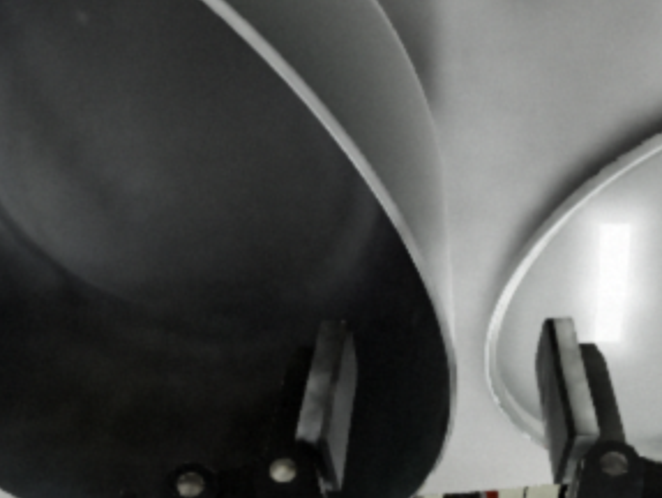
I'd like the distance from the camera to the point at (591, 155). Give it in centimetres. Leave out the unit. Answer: 19.0
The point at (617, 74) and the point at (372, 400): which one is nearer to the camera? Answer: point at (617, 74)
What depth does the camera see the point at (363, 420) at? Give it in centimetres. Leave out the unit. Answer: 20.5
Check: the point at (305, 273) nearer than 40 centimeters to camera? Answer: Yep.
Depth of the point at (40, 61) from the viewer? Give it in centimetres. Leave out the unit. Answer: 19.7
